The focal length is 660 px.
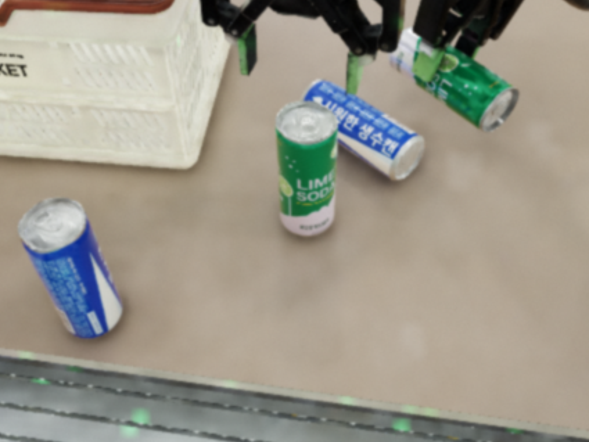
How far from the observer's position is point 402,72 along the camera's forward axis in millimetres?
695

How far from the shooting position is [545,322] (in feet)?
1.92

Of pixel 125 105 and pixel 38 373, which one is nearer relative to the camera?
pixel 125 105

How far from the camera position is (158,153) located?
0.69 meters

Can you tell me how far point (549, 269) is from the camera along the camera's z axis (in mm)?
618

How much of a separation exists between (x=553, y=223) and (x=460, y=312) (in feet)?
0.46

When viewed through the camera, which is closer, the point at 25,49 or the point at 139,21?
the point at 139,21

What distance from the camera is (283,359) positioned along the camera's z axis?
565 millimetres

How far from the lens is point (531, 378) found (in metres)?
0.55

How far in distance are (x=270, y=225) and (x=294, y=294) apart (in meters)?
0.08

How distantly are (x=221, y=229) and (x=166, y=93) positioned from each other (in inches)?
5.60

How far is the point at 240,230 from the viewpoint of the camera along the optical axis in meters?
0.65

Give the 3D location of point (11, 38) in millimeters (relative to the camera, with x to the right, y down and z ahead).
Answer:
(-255, -165, 570)

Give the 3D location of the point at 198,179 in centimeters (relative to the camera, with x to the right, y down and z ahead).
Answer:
(-10.1, -4.4, 69.0)

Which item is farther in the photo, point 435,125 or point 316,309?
point 435,125

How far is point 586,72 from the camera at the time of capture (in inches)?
30.88

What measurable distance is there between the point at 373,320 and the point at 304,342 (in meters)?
0.06

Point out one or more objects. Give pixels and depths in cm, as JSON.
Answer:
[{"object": "cream shopping basket", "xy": [139, 93], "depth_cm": 62.0}]
